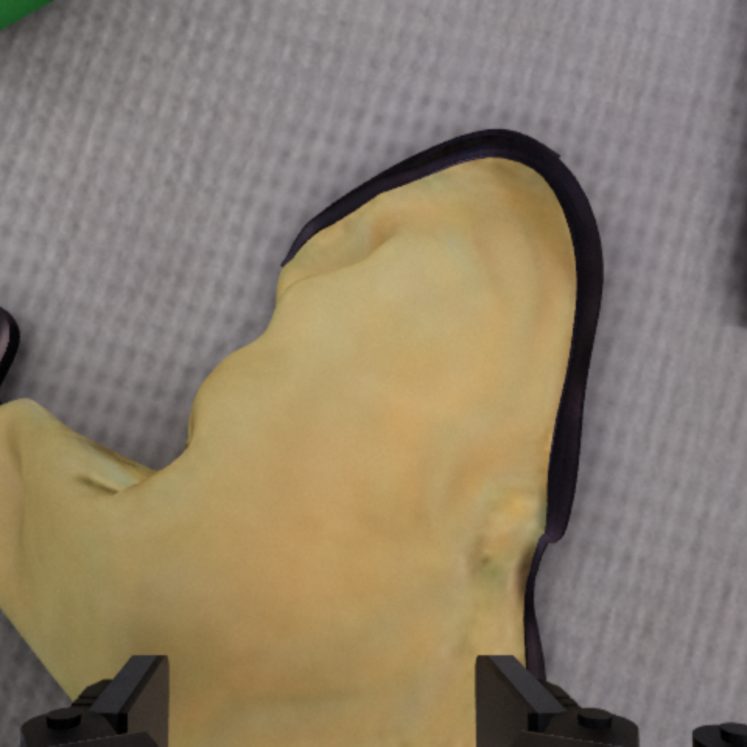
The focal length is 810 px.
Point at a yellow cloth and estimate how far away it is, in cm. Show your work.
Location: (400, 467)
Edge pixels: (0, 607), (585, 399)
Apparent size = √((585 - 0)² + (607 - 399)²) = 621 px
Physical size ≈ 22.6 cm
Depth = focal length · physical size / apparent size = 810 · 22.6 / 621 = 29.5 cm
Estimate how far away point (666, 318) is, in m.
0.321
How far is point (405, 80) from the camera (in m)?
0.329
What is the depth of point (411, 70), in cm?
32.9
